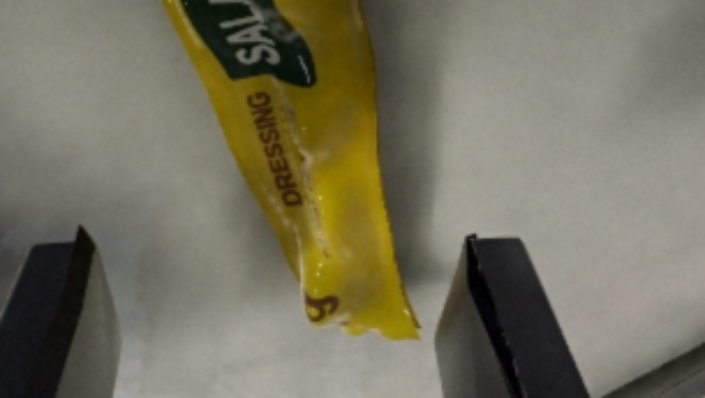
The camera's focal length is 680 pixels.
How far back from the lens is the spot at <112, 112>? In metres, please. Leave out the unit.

0.102

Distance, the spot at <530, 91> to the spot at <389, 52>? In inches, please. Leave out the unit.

0.8

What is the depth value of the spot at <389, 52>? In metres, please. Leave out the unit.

0.092

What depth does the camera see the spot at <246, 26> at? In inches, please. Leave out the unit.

3.3

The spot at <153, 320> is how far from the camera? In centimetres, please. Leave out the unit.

16.3

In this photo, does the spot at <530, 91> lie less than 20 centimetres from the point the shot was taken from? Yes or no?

yes

